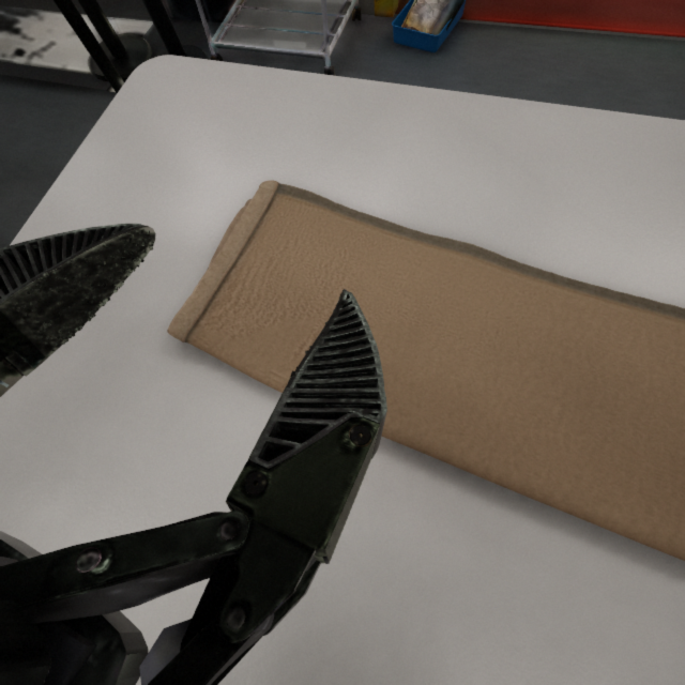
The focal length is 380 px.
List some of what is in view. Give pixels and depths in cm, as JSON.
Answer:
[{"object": "blue bin", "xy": [415, 40], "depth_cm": 157.2}, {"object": "rack", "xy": [271, 34], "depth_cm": 161.3}, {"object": "container", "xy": [448, 13], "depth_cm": 154.1}]

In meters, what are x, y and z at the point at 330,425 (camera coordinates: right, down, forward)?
(-0.003, 0.020, 0.094)

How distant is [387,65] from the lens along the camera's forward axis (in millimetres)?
1588

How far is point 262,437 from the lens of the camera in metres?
0.092

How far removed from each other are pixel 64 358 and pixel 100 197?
16.8 cm

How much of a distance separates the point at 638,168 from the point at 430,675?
40.8 centimetres

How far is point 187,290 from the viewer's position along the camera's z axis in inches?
12.98

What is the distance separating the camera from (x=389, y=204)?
339 millimetres

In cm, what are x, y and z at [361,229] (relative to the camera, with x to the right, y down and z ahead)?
(1.6, -9.5, 32.3)

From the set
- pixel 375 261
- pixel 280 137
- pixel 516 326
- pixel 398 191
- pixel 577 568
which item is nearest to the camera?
pixel 577 568

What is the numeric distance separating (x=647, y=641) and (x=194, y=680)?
10.56 inches

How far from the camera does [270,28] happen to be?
162.3 centimetres

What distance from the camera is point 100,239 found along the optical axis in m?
0.144

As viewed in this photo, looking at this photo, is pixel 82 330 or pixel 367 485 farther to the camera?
pixel 82 330

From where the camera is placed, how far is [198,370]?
0.302 meters

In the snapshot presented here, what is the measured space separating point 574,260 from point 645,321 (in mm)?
67

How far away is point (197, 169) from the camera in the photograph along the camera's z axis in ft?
1.242

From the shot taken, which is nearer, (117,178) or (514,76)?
(117,178)
